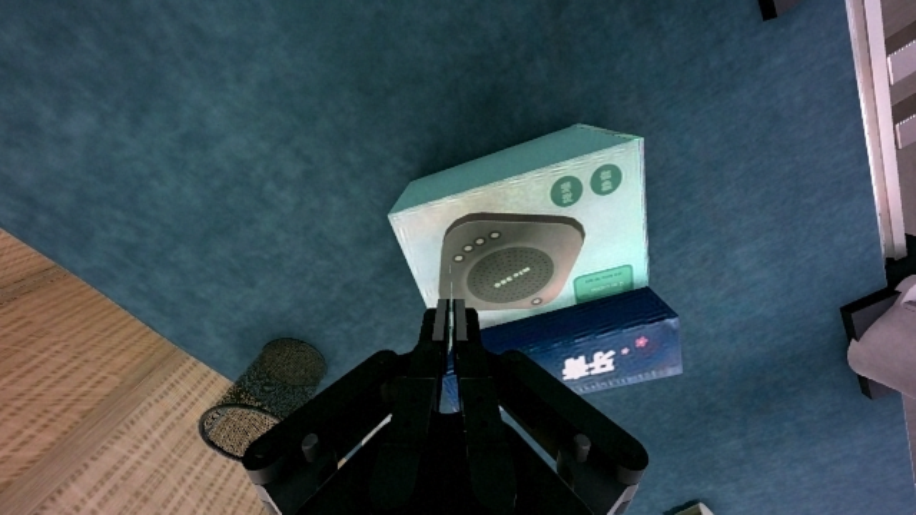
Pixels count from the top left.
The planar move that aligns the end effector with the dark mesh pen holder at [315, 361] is 16.8 centimetres to the left and 16.7 centimetres down.
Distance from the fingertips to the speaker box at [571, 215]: 10.2 centimetres.
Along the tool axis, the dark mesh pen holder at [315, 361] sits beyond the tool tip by 13.7 centimetres.
